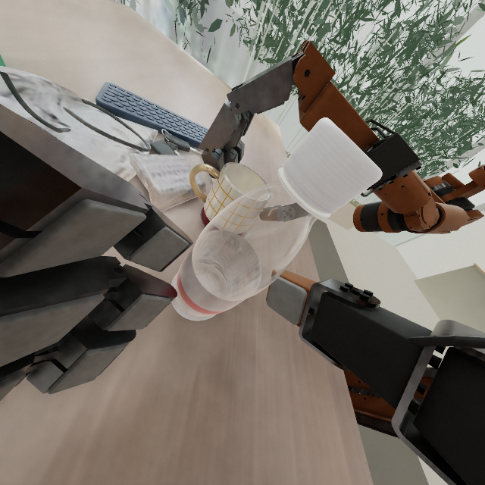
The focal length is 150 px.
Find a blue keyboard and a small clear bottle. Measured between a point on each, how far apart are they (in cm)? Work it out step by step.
Blue keyboard: at (189, 132), depth ≈ 36.3 cm
Small clear bottle: at (202, 289), depth ≈ 9.5 cm
Difference in the image plane ≈ 31.7 cm
Depth difference = 36.3 - 9.5 = 26.8 cm
Distance = √(difference in the image plane² + depth difference²) = √(31.7² + 26.8²) = 41.5 cm
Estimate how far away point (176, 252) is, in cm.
9.6
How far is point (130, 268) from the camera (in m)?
0.093
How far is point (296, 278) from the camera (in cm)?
9.8
